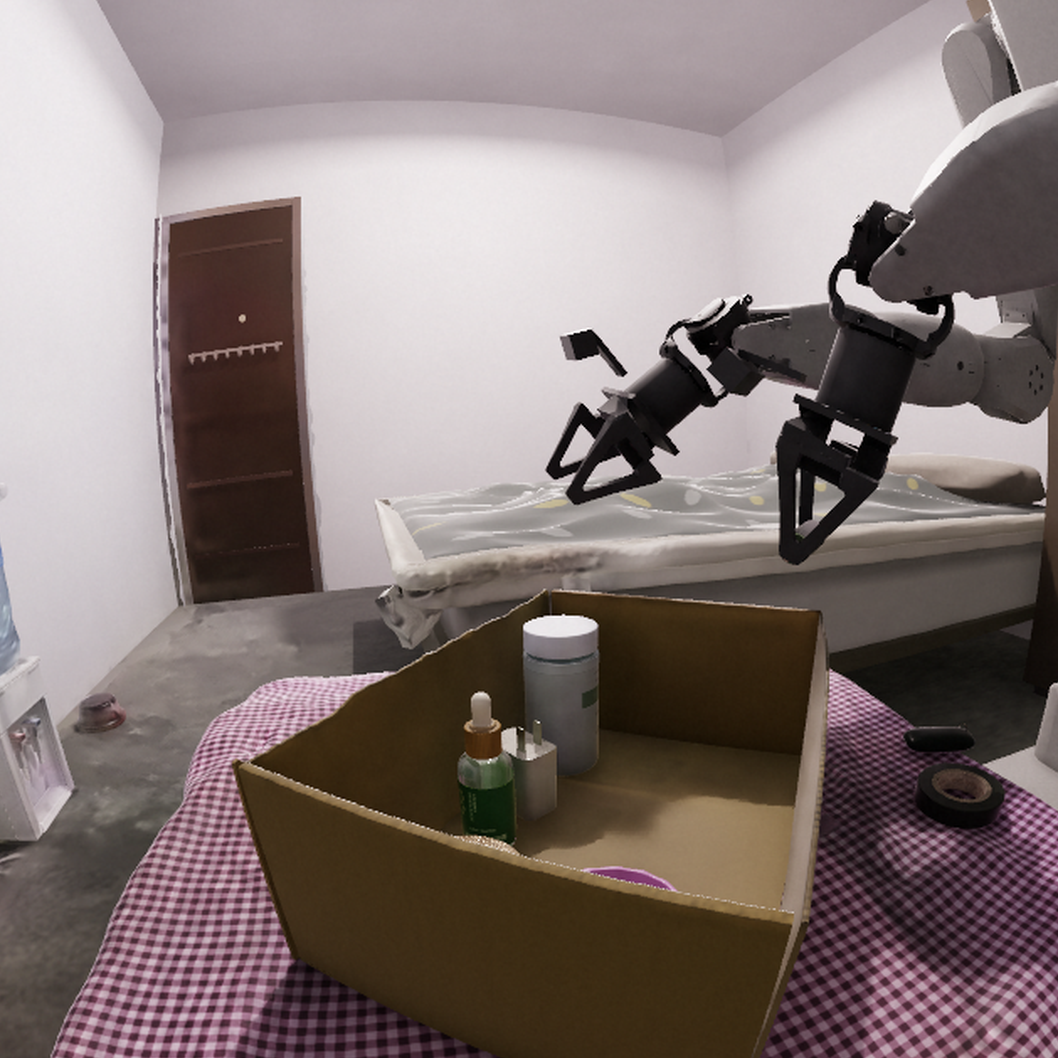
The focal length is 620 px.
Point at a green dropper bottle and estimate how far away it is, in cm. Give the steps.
Position in the image: (483, 813)
Endpoints: (459, 800), (514, 797)
Apparent size = √((514 - 459)² + (800 - 797)²) = 55 px
Real size ≈ 3.0 cm
Distance = focal length × real size / apparent size = 620 × 3.0 / 55 = 33.8 cm
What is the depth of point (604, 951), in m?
0.152
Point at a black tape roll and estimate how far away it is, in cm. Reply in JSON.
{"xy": [989, 786], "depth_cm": 29.2}
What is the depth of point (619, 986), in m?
0.153
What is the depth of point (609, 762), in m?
0.415
